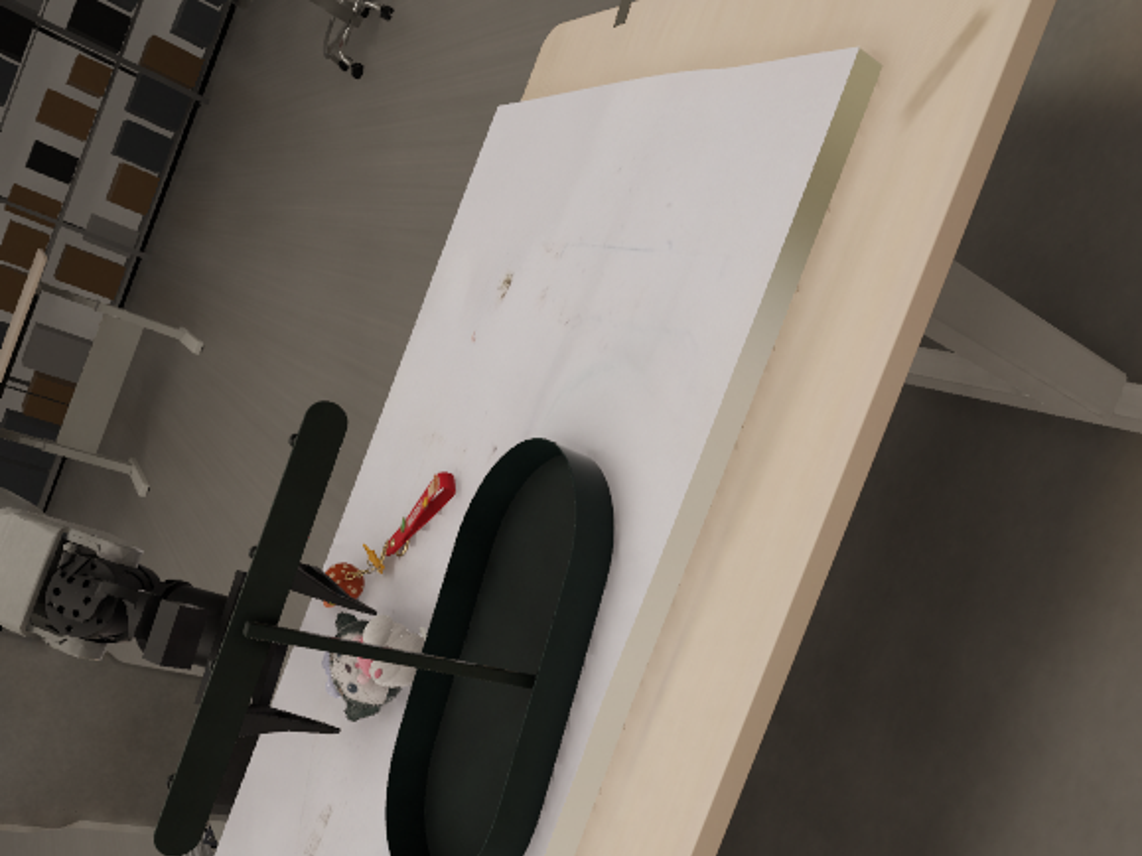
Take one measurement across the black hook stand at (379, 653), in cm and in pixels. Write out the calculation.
Real size: about 19.8 cm
Endpoints: (233, 612), (569, 708)
Apparent size = sqrt((569 - 233)^2 + (708 - 612)^2) = 349 px
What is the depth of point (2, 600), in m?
0.842
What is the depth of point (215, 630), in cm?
78.7
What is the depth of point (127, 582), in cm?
82.4
